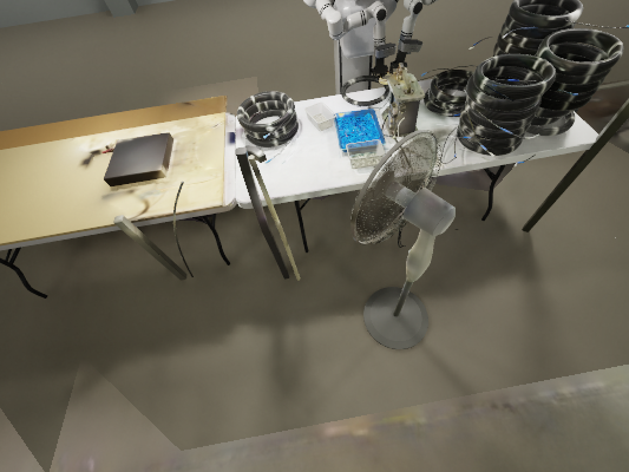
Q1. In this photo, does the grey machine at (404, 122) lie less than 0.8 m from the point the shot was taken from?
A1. no

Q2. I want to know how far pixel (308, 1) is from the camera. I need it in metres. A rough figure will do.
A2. 1.5

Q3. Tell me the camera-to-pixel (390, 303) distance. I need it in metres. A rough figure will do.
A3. 1.8

